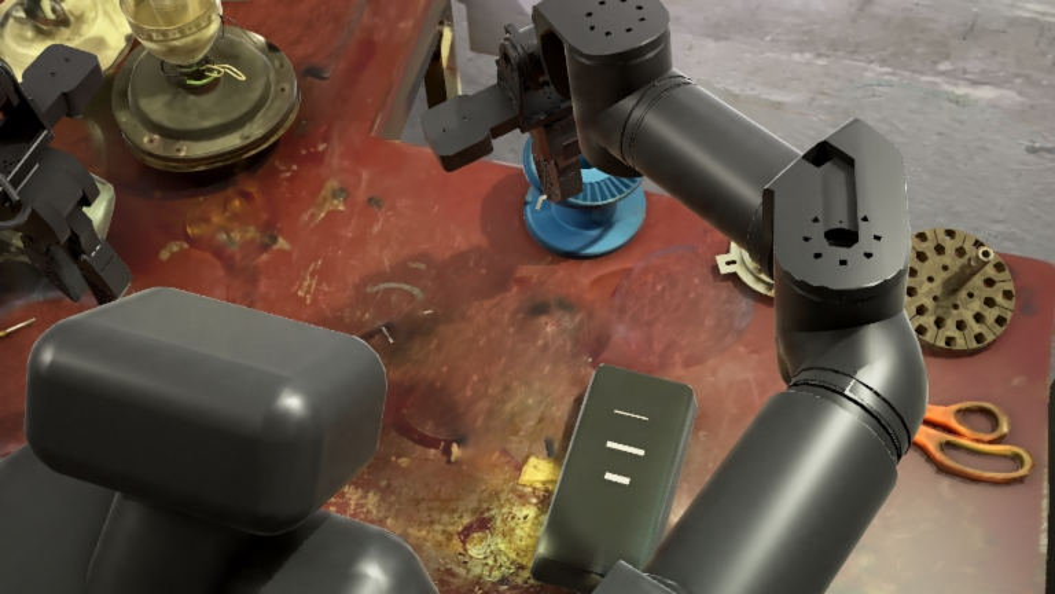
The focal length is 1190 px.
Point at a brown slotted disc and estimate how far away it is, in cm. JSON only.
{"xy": [956, 299], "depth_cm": 121.9}
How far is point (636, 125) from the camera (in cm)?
84.2
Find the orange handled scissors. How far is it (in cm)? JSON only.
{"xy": [963, 435], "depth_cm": 115.6}
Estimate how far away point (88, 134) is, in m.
1.408
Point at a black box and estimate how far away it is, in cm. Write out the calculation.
Location: (566, 553)
Endpoints: (562, 467), (673, 502)
Span in the image = sqrt((673 - 562)^2 + (502 - 467)^2) = 116 px
Real span: about 10.8 cm
Distance = focal length * real span / span in the image = 1190 * 10.8 / 116 = 110.8 cm
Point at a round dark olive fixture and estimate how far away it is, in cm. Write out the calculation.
Location: (231, 113)
Endpoints: (114, 85), (299, 85)
Span in the image = 299 - 114 = 185 px
Real span: about 21.3 cm
Distance = focal length * real span / span in the image = 1190 * 21.3 / 185 = 137.0 cm
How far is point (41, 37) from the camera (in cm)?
138.5
